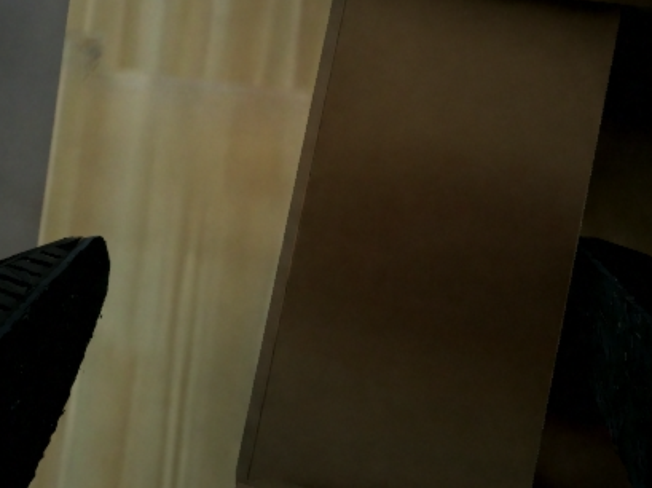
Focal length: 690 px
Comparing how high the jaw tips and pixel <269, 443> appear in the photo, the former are higher.
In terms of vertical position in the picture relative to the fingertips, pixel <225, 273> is further down.
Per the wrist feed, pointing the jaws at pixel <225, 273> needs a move down.
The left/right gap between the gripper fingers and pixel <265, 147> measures 1 inch to the left.
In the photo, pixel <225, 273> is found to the left of the gripper.
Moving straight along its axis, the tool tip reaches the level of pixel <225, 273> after 4 inches.
